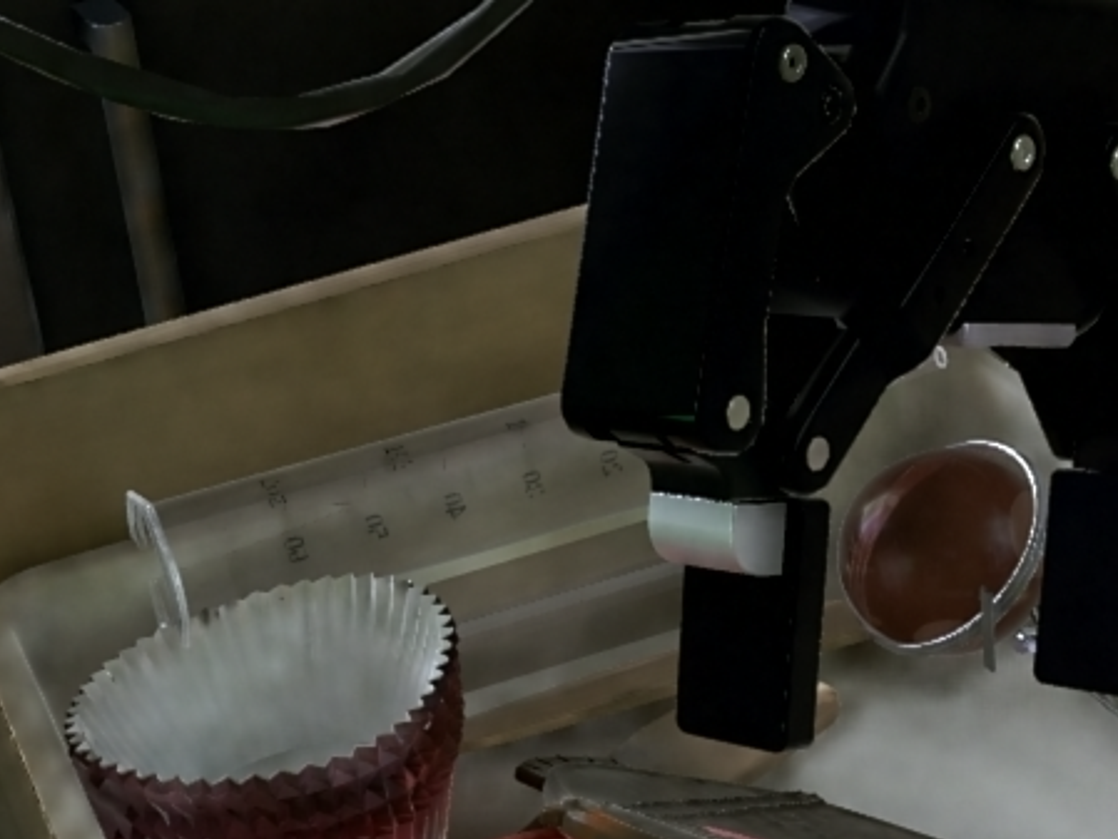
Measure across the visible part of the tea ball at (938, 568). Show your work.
True span ≈ 4.3 cm
Edges: (930, 657), (950, 445)
Span in pixels = √((950 − 930)² + (657 − 445)²) = 213 px
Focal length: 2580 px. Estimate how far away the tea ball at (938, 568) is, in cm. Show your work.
Depth = focal length × true span ÷ span in pixels = 2580 × 4.3 ÷ 213 = 52.1 cm
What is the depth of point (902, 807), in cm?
49.4
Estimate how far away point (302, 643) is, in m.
0.52
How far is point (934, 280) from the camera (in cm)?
37.0
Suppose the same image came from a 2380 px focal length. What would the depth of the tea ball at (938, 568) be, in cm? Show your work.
Depth = focal length × true span ÷ span in pixels = 2380 × 4.3 ÷ 213 = 48.0 cm
